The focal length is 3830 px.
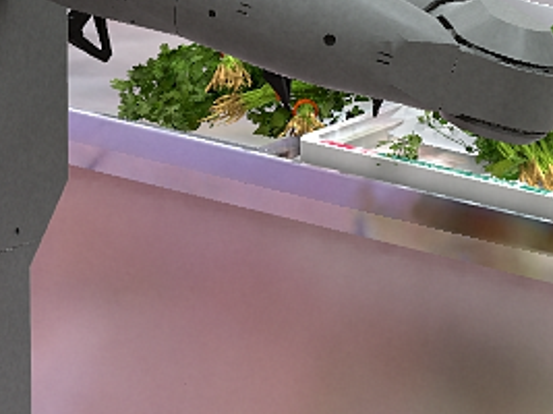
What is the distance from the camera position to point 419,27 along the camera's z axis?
3.404 meters

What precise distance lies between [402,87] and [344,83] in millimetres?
56

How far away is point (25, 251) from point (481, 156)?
83.1 cm

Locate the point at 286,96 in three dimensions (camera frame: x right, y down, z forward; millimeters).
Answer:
(11, -115, 3971)

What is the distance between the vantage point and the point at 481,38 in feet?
11.190

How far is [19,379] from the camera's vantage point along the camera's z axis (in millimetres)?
3809

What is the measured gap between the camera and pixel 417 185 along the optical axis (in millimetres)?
4387

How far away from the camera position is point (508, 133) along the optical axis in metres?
3.415

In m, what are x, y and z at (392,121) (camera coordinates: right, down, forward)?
(0.139, -0.103, 4.590)

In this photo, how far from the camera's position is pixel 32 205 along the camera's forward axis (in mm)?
3773

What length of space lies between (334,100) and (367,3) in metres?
1.233

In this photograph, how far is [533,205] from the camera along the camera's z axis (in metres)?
4.292

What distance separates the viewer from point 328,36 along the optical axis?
341.9 centimetres

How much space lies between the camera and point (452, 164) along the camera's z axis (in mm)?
4489

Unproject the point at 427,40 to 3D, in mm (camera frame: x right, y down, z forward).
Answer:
(134, -148, 3397)
